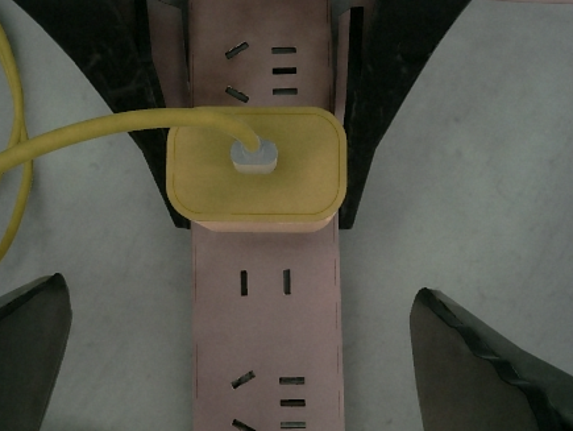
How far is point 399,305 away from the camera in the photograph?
0.761ft

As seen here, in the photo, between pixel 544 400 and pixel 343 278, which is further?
pixel 343 278

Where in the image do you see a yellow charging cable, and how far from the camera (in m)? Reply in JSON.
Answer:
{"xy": [183, 117], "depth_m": 0.122}

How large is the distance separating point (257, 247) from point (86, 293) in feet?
0.219

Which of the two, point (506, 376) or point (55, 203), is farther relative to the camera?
point (55, 203)

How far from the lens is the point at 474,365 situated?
0.106m

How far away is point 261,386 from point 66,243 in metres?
0.085

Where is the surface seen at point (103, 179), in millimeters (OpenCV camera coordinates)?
(-62, -12, 237)

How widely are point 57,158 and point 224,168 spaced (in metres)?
0.096

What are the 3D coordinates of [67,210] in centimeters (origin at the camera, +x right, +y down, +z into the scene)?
(-7.4, -0.2, 23.6)

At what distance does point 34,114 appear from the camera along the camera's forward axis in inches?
9.40

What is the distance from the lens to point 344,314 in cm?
23.2

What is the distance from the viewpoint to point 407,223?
23.4 centimetres

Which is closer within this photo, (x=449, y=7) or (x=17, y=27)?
(x=449, y=7)

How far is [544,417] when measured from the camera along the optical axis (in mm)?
83

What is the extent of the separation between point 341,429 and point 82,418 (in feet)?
0.290

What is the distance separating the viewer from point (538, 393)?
8.6cm

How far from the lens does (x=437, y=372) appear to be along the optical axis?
0.128m
